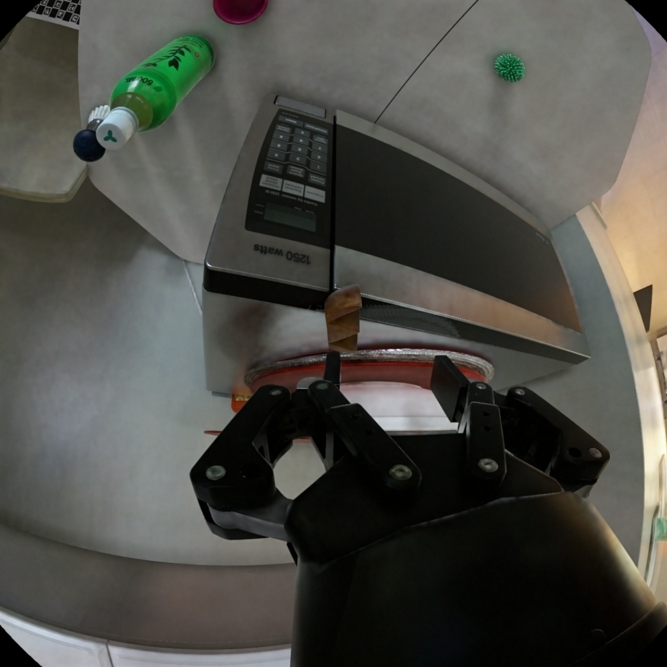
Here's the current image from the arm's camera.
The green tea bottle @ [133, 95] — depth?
16 cm.
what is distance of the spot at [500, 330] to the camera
28 cm.
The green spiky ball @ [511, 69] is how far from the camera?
22 cm.
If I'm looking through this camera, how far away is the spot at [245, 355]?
35 cm.
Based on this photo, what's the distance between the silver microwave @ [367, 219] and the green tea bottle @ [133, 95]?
24 cm.
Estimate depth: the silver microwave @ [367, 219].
25 cm.
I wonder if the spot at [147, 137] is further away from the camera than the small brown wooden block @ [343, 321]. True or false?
True.
